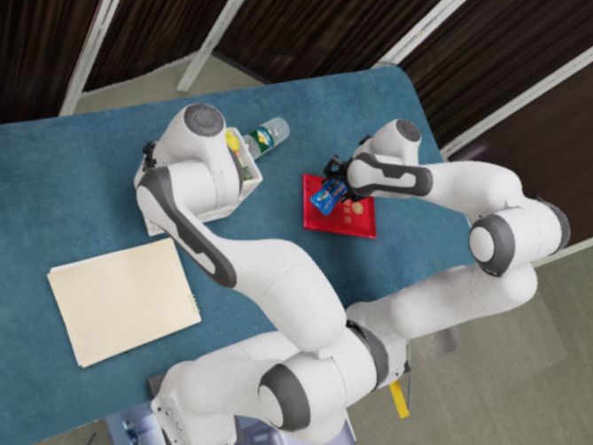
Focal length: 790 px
The distance between the lens and the cream file folder located at (91, 292) is 5.8 ft.
The distance separating the cream file folder located at (91, 292) and the clear plastic bottle located at (274, 136) is roughly 2.0 ft.
The width of the cream file folder located at (91, 292) is about 1.0 ft.
The distance between the lens and the clear plastic bottle is 6.8 ft.
